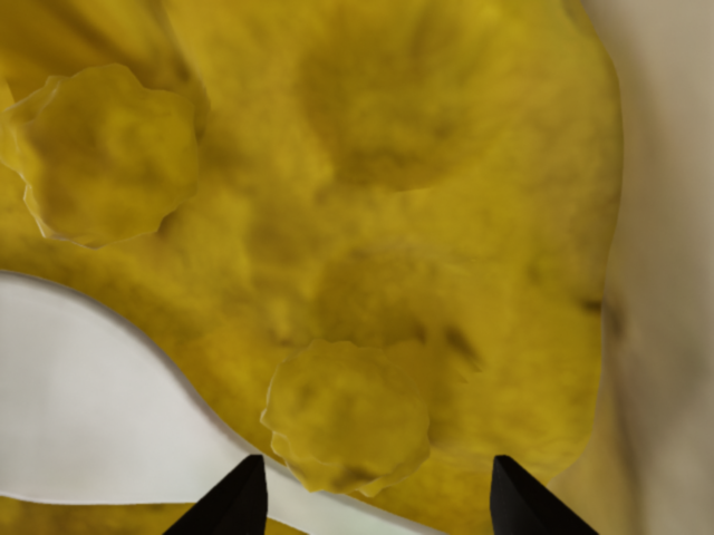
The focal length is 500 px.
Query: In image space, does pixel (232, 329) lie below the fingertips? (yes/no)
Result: No.
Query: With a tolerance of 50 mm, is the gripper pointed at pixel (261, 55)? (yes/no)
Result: No.
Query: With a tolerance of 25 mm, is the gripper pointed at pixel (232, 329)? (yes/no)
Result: No.
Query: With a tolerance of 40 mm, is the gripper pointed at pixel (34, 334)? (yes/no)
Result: No.
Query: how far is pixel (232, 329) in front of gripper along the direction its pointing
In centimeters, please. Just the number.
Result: 4.4
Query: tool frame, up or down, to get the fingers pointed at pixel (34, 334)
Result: up
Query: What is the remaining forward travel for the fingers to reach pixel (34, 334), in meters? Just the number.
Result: 0.035
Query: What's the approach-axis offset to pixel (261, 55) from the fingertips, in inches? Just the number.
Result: 1.4
